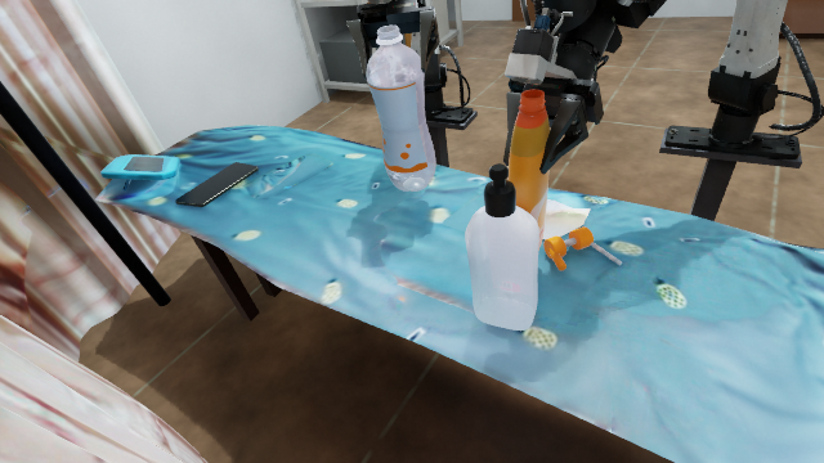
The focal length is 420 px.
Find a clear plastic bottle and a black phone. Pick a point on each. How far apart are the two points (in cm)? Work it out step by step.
Clear plastic bottle: pixel (399, 107), depth: about 63.2 cm
Black phone: pixel (207, 190), depth: about 92.9 cm
Gap across the image: about 44.1 cm
Depth gap = 92.9 - 63.2 = 29.7 cm
Distance = sqrt(gap across the image^2 + depth gap^2) = sqrt(44.1^2 + 29.7^2) = 53.2 cm
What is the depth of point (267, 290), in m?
1.285
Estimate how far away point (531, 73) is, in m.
0.407
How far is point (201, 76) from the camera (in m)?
1.834
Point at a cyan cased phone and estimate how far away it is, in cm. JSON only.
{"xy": [116, 167], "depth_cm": 97.9}
